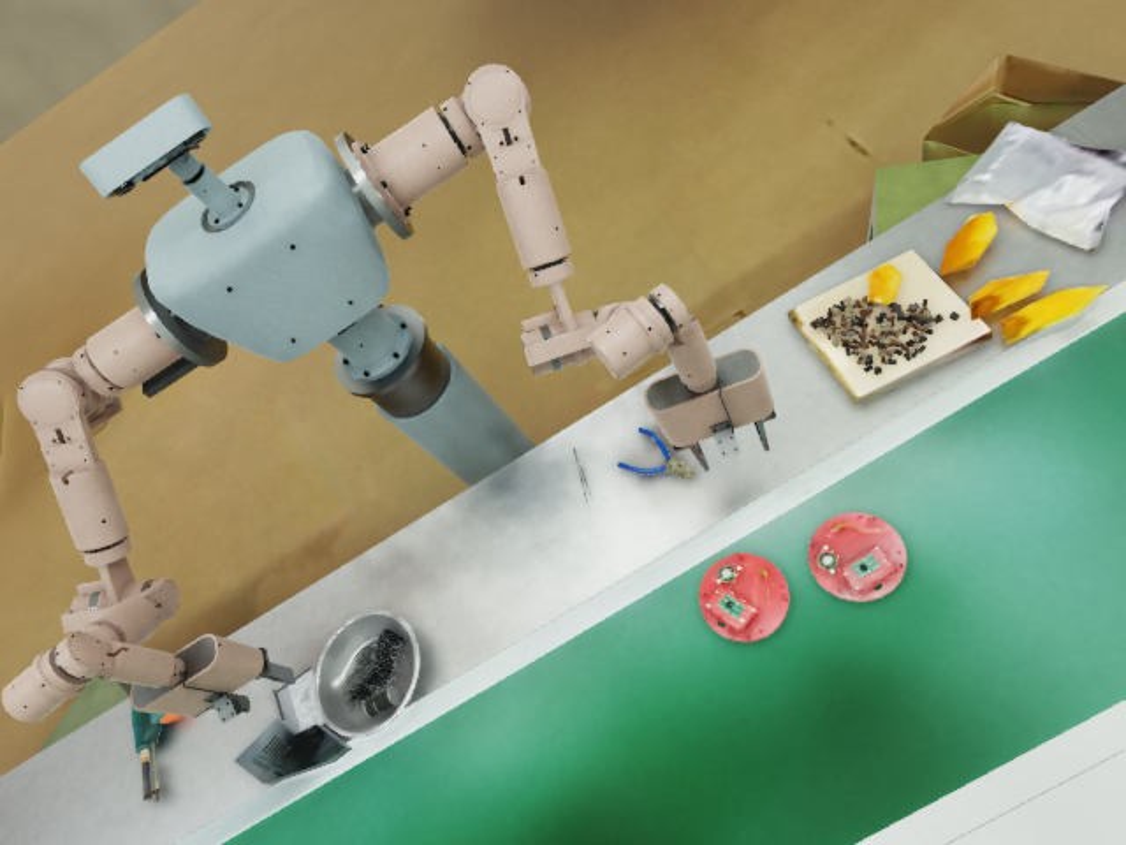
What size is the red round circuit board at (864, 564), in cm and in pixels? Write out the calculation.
Actual size ~ 12.6 cm
Edges: (823, 523), (891, 591)
Size in the image = sqrt((891 - 823)**2 + (591 - 523)**2) = 96 px
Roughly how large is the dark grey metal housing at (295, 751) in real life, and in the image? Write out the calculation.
Actual size ~ 12.3 cm
Edges: (265, 783), (321, 725)
Size in the image = sqrt((321 - 265)**2 + (783 - 725)**2) = 81 px
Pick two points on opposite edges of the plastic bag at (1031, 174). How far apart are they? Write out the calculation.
Actual size ~ 21.2 cm
Edges: (980, 157), (1113, 203)
Size in the image = sqrt((1113 - 980)**2 + (203 - 157)**2) = 141 px
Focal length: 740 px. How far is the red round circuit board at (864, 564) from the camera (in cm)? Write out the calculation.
Distance = focal length * actual size / size in the image = 740 * 12.6 / 96 = 97.1 cm
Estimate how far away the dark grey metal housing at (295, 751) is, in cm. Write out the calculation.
Distance = focal length * actual size / size in the image = 740 * 12.3 / 81 = 112.4 cm
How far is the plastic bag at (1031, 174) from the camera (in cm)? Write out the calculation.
Distance = focal length * actual size / size in the image = 740 * 21.2 / 141 = 111.3 cm
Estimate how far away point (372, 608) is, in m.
1.287
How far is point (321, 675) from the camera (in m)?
1.223
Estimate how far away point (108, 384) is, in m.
1.099
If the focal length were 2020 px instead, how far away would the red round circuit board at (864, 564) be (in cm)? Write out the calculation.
Distance = focal length * actual size / size in the image = 2020 * 12.6 / 96 = 265.1 cm
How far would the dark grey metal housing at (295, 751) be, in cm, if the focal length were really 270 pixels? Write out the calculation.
Distance = focal length * actual size / size in the image = 270 * 12.3 / 81 = 41.0 cm
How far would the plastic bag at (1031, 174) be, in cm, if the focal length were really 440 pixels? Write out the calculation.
Distance = focal length * actual size / size in the image = 440 * 21.2 / 141 = 66.2 cm
